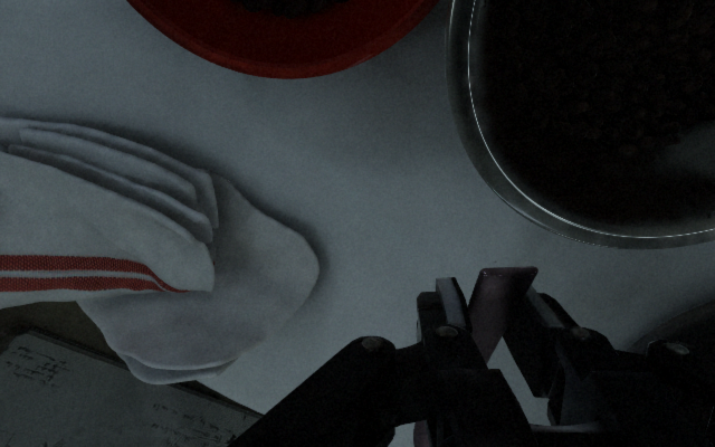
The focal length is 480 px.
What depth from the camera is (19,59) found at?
269 millimetres

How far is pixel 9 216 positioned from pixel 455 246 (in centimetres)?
27.5

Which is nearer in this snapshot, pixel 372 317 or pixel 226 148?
pixel 226 148

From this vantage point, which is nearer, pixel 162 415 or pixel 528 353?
pixel 528 353

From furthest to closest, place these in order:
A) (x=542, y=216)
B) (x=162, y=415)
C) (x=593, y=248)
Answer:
(x=162, y=415)
(x=593, y=248)
(x=542, y=216)

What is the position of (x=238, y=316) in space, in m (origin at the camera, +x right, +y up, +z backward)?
(-0.080, -0.063, -0.324)

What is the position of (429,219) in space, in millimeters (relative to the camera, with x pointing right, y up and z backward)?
(47, 3, -315)

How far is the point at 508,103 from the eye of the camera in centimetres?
23.9

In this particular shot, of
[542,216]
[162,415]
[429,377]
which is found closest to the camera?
[429,377]

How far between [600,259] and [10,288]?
0.380m

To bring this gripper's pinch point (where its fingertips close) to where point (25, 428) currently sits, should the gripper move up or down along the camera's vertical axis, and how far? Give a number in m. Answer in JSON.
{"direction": "down", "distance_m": 0.507}

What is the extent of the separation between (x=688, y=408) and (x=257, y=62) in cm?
19.3

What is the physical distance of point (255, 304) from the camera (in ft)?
1.087

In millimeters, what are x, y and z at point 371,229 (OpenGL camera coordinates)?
(9, -4, -321)

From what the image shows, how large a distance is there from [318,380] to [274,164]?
213 mm

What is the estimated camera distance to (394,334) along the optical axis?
1.226ft

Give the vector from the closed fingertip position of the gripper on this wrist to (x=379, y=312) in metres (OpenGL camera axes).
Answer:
(-0.025, -0.039, -0.197)

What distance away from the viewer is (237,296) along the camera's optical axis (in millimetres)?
332

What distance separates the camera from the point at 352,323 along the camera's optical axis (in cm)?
36.9

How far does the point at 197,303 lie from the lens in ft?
1.075

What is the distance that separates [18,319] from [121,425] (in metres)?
0.438

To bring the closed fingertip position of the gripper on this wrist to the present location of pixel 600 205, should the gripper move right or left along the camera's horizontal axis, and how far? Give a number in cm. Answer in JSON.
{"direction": "right", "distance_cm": 7.8}

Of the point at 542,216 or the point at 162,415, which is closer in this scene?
the point at 542,216

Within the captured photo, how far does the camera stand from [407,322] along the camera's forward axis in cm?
36.6

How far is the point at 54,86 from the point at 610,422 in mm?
313

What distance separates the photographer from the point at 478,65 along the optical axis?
0.672 feet

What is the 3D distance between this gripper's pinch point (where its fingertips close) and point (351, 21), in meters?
0.141
